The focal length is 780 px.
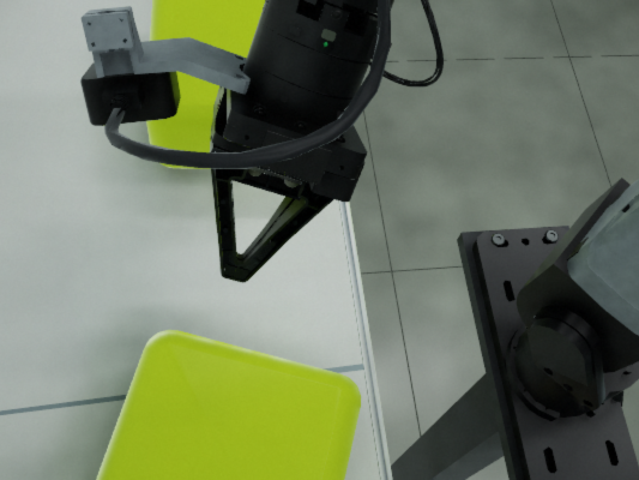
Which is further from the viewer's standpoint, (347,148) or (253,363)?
(253,363)

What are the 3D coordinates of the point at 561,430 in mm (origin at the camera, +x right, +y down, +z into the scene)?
(149, 117, 479)

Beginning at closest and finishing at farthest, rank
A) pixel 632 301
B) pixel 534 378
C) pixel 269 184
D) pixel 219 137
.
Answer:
pixel 632 301 < pixel 219 137 < pixel 269 184 < pixel 534 378

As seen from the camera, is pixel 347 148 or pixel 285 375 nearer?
pixel 347 148

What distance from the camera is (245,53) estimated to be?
52.1 centimetres

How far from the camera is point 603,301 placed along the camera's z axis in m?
0.359

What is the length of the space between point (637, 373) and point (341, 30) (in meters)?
0.254

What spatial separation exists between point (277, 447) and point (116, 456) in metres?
0.083

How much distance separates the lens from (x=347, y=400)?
430 millimetres

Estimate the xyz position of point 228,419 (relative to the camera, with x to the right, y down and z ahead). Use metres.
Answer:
(-0.048, 0.095, 0.416)

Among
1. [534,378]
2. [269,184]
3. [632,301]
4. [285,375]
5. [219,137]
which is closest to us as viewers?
[632,301]

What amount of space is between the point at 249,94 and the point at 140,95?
5.0cm

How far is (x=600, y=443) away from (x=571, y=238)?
164mm

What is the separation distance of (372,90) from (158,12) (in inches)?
12.29

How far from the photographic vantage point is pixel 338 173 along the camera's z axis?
355 millimetres

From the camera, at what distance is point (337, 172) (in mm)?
355

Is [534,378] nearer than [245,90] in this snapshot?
No

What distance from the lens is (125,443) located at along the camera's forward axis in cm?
40.7

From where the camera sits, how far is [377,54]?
0.280 metres

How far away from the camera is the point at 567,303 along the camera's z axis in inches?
14.99

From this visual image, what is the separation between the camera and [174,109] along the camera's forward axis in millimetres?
379

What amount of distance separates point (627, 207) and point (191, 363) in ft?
0.776

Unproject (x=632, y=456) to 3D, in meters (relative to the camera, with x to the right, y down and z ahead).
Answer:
(0.191, 0.132, 0.476)
